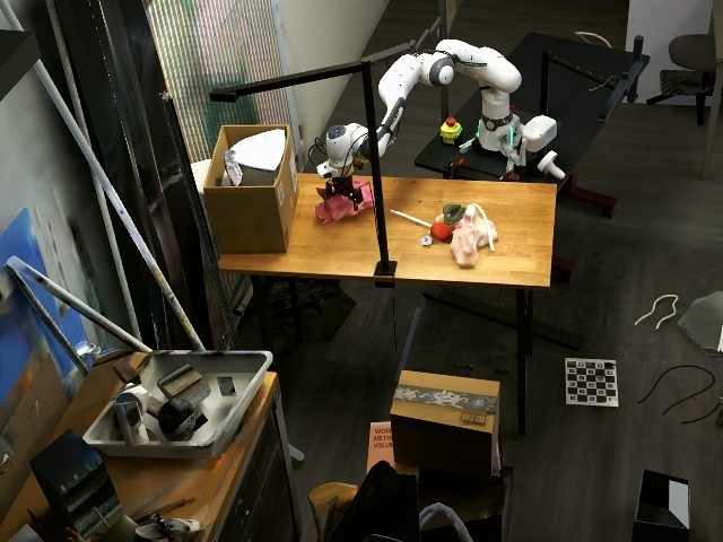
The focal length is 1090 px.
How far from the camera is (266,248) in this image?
4036 mm

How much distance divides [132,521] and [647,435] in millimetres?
2267

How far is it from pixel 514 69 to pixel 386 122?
0.60m

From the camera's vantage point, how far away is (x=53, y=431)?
3.48 metres

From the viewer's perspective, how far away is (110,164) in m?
3.52

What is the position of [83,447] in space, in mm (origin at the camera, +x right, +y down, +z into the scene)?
(-767, 487, 3001)

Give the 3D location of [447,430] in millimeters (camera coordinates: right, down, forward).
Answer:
(276, 510, 3479)

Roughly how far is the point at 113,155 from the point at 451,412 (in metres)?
1.37

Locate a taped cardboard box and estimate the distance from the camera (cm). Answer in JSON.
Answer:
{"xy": [440, 427], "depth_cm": 347.9}

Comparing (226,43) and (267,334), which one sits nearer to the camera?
(267,334)

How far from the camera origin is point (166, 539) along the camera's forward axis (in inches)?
119.54

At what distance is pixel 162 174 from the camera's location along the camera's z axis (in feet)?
12.97

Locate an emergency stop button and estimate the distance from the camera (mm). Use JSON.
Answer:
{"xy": [451, 138], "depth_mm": 4541}

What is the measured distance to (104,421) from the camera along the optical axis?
3291 mm

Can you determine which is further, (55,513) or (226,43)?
(226,43)

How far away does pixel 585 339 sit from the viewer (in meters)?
4.82

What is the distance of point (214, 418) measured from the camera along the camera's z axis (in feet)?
10.96

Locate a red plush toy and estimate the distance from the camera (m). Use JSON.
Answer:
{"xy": [441, 236], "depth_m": 3.995}

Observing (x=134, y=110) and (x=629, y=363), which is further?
(x=629, y=363)

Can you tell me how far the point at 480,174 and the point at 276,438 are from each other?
4.815ft
